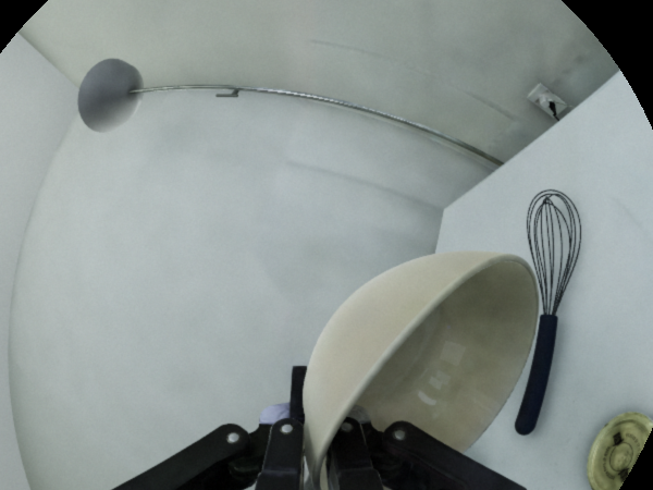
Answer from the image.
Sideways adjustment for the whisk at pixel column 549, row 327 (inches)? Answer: About 9.1 inches to the right.
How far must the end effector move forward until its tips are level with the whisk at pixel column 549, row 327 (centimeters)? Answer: The whisk at pixel column 549, row 327: 4.3 centimeters.
